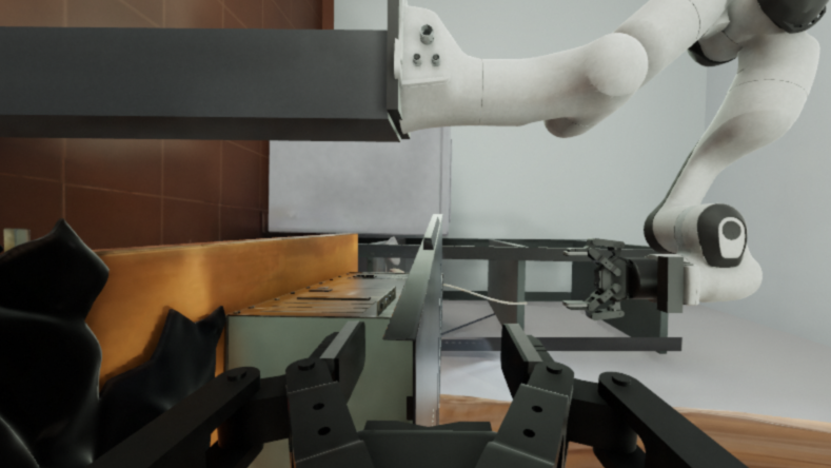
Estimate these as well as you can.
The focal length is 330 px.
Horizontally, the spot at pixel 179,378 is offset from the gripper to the left.
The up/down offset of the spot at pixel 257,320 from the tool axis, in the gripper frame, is 4.2 cm down.
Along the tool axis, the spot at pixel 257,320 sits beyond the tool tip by 13.8 cm.
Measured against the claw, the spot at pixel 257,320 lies left.
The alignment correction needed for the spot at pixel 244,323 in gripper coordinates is 16.9 cm to the left and 4.4 cm down.
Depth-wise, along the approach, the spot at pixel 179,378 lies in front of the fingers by 6.9 cm.
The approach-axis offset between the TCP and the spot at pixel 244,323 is 13.8 cm.
